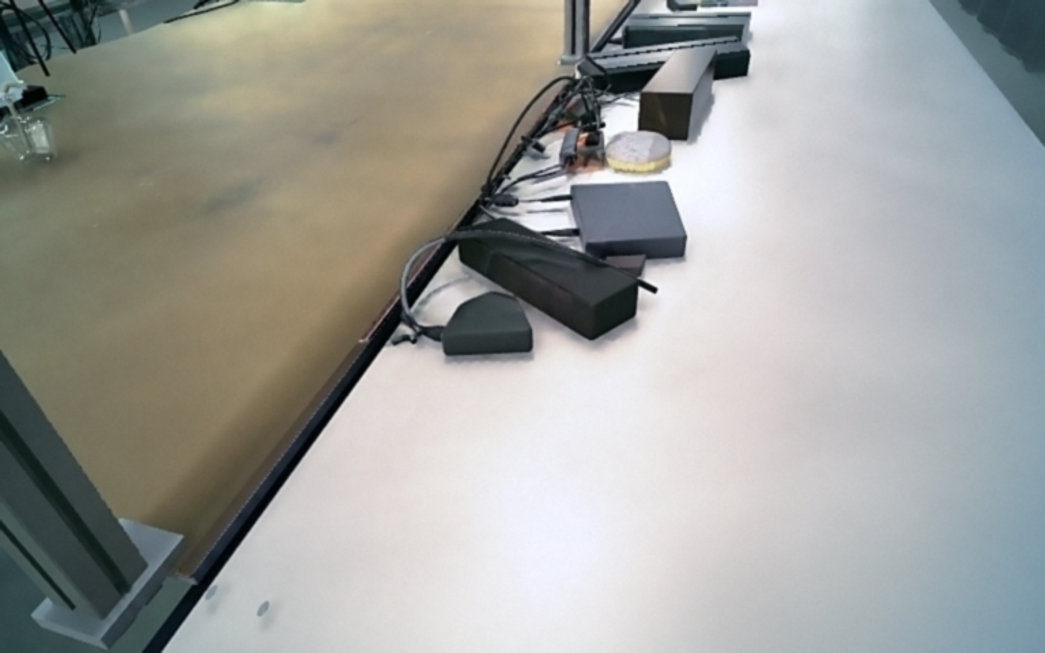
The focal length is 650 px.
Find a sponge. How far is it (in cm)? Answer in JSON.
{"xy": [629, 157], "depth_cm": 91.7}
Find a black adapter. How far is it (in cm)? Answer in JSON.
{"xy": [485, 321], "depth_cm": 61.8}
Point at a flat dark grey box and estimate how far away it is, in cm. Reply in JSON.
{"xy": [603, 219], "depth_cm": 76.6}
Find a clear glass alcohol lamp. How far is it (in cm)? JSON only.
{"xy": [38, 148], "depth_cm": 98.1}
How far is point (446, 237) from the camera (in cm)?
67.2
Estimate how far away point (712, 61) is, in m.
1.107
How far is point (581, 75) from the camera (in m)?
1.214
